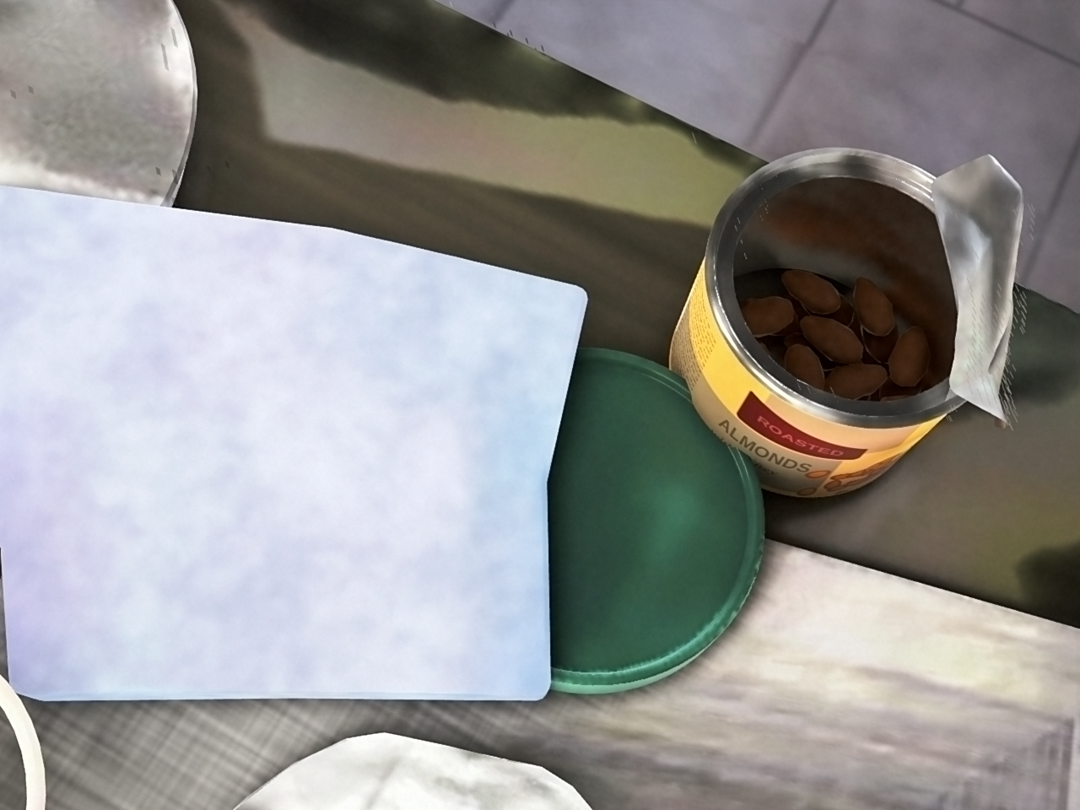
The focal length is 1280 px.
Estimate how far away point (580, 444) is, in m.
0.374
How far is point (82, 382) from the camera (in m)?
0.356
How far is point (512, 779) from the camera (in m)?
0.332
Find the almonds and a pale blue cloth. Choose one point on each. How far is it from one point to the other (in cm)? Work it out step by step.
Almonds: pixel (839, 342), depth ≈ 39.3 cm
Pale blue cloth: pixel (240, 502), depth ≈ 35.1 cm
Offset in the image plane ≈ 17.9 cm
Depth offset = 39.3 - 35.1 = 4.2 cm
Distance = √(offset in the image plane² + depth offset²) = √(17.9² + 4.2²) = 18.4 cm
